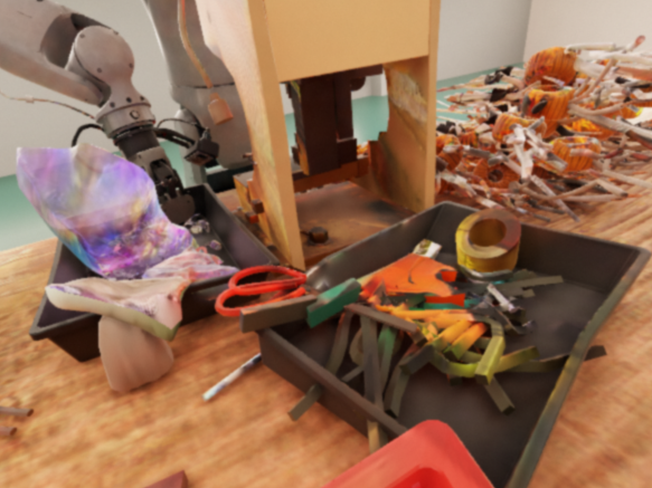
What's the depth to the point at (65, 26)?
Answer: 530 millimeters.
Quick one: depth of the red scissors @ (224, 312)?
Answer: 337 millimeters.
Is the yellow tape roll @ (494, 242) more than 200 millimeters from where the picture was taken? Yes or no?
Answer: yes
